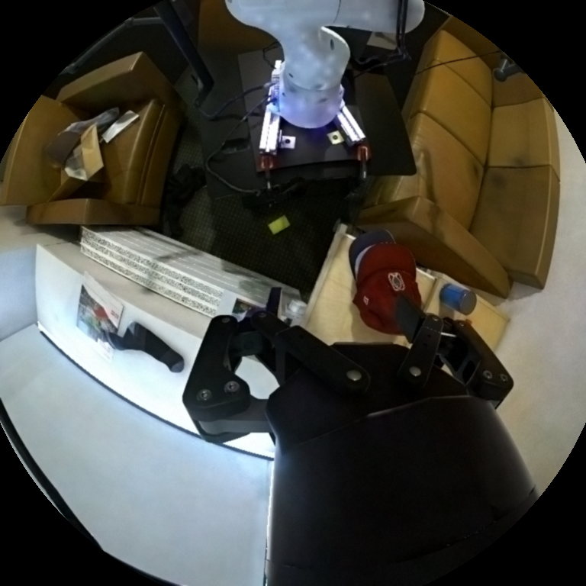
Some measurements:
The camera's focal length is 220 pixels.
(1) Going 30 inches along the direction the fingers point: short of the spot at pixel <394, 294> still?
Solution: No
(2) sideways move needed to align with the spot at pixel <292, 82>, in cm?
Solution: 4.6 centimeters to the left.
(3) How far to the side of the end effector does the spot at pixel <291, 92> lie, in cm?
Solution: 4.8 centimeters to the left, roughly.
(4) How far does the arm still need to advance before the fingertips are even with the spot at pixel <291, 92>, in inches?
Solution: I'd say 11.8 inches.
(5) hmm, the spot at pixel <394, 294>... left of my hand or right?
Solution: Right, I think.
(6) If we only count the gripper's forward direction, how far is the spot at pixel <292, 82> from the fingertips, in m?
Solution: Approximately 0.266 meters.
